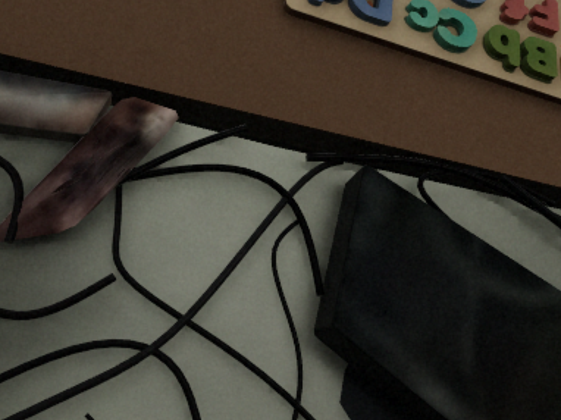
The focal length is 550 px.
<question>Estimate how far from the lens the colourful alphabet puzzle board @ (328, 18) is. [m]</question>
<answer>Somewhere near 0.392 metres.</answer>
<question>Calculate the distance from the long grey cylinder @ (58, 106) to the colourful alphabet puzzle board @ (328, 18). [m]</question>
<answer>approx 0.197 metres</answer>
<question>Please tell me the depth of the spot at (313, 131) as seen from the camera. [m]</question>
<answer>About 0.371 metres from the camera.</answer>
